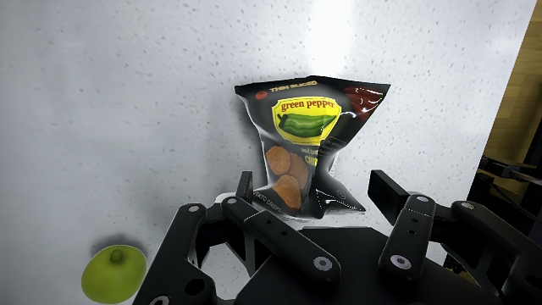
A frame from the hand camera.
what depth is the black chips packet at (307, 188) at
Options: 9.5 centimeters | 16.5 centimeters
16.5 centimeters
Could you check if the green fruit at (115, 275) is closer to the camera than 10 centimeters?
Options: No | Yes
No
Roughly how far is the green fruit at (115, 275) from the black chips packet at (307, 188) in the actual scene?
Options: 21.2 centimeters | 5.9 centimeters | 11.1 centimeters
21.2 centimeters
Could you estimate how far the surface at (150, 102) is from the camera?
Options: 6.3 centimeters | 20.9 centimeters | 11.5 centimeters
20.9 centimeters
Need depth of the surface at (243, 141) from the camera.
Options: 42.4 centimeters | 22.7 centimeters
22.7 centimeters
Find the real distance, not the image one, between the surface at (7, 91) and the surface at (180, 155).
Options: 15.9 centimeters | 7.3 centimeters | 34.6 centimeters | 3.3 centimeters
15.9 centimeters
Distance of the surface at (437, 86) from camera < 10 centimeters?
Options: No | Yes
No
